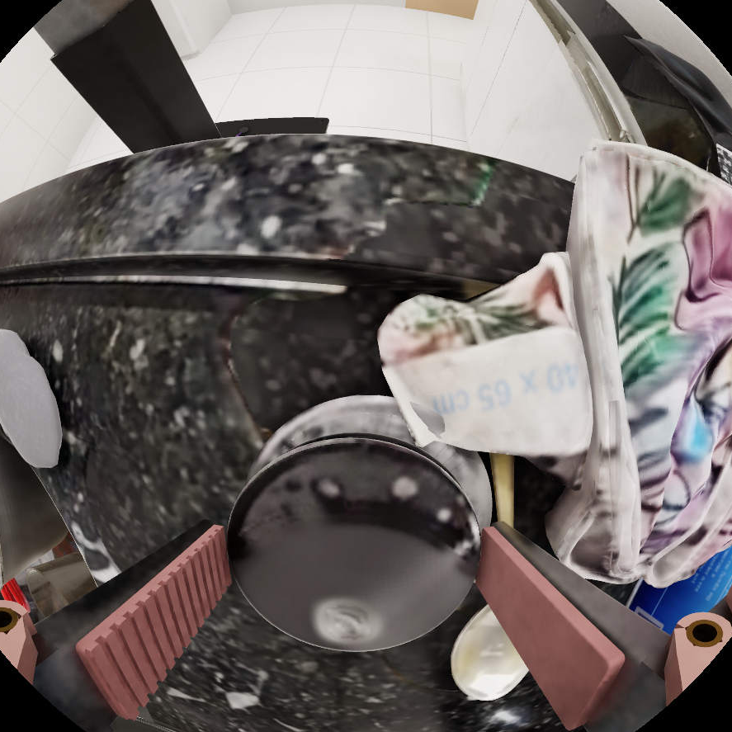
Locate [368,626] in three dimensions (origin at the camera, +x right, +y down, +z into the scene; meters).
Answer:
(0.001, 0.074, 0.070)

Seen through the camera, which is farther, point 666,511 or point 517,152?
point 517,152

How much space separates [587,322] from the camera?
61mm

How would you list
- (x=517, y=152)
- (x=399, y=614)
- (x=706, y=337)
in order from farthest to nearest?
(x=517, y=152) → (x=399, y=614) → (x=706, y=337)

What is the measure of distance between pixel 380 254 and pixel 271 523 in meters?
0.076

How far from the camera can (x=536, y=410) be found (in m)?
0.067

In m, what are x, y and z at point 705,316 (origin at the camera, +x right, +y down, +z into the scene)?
(0.084, -0.011, 0.047)

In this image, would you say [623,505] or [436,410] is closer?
[623,505]

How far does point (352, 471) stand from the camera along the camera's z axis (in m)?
0.073

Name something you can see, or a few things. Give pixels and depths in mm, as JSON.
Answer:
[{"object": "dark short cylinder", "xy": [383, 550], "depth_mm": 72}, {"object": "floral dish cloth", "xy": [550, 359], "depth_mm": 63}]

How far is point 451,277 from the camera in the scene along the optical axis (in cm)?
8.6

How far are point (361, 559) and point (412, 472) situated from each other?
2.7 centimetres

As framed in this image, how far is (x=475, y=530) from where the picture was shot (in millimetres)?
73

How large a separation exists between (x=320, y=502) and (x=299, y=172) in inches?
3.70

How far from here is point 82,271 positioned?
9.8 cm

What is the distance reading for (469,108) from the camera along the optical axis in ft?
3.017

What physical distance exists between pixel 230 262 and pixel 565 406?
0.327 ft

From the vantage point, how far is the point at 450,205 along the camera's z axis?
0.085 metres
